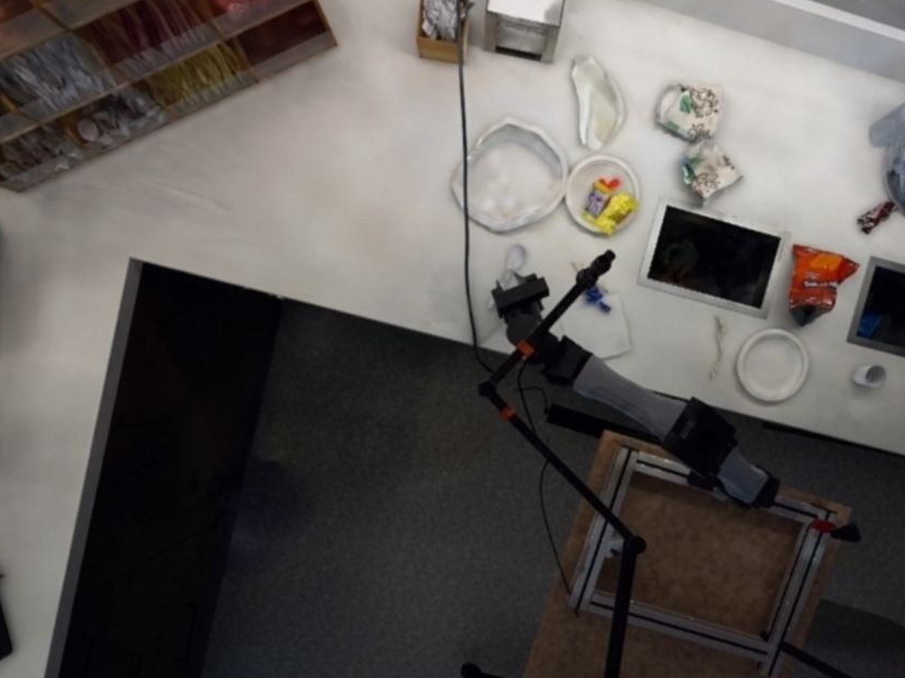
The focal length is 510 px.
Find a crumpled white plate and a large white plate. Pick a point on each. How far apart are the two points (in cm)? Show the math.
Crumpled white plate: pixel (608, 120), depth ≈ 103.5 cm
Large white plate: pixel (547, 173), depth ≈ 103.5 cm
Difference in the image plane ≈ 16.2 cm
Depth difference = 103.5 − 103.5 = 0.0 cm
Total distance = √(difference in the image plane² + depth difference²) = √(16.2² + 0.0²) = 16.2 cm
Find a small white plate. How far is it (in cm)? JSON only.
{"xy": [602, 169], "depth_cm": 103.8}
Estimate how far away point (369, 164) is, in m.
1.017
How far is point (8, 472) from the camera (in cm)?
102.2
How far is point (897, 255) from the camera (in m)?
1.090
